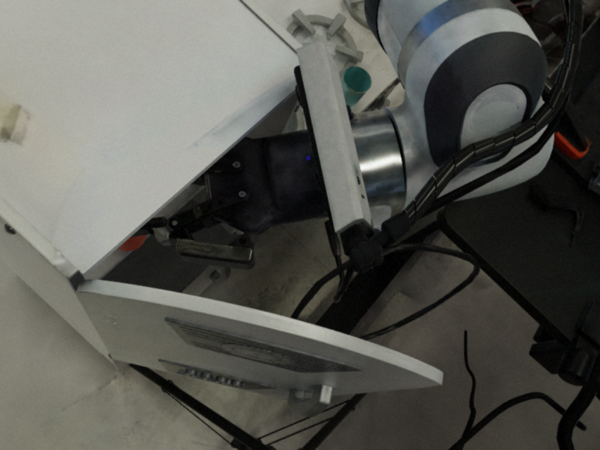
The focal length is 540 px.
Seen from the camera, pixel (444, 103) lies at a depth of 14.0 inches.
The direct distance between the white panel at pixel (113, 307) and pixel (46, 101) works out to 5.9 inches.
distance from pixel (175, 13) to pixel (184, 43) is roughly 1.1 inches
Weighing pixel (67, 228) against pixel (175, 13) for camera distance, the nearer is pixel (67, 228).
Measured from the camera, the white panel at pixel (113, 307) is 14.2 inches away.
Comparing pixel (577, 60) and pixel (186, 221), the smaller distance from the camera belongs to pixel (577, 60).
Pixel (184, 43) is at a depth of 16.5 inches.
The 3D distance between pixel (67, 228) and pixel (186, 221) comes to 3.8 inches.
